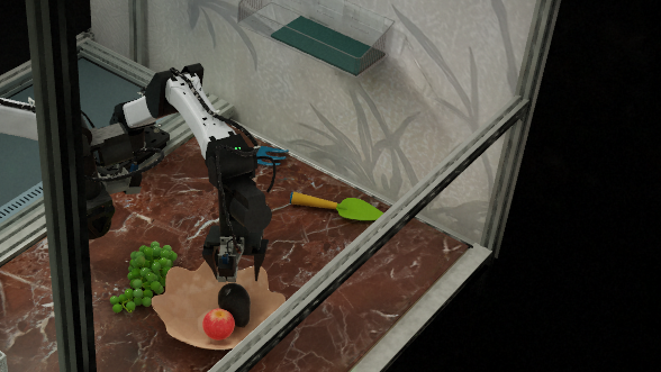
nearer the camera, the red fruit at column 214, row 329 or the spatula at column 358, row 206:
The red fruit
the spot at pixel column 59, row 334 or the spot at pixel column 138, row 350 farther away:
The spot at pixel column 138, row 350
farther from viewpoint the spot at pixel column 399, row 134 vs the spot at pixel column 653, row 361:
The spot at pixel column 653, row 361
the spot at pixel column 174, row 269 vs the spot at pixel column 548, row 127 nearer camera:
The spot at pixel column 174, row 269
distance the spatula at column 358, row 206 to the red fruit at column 214, row 329:
0.53 m
distance camera to the spot at pixel column 331, row 114:
2.59 m
est. distance the spot at pixel column 399, row 134 to the spot at pixel column 331, row 114:
0.19 m
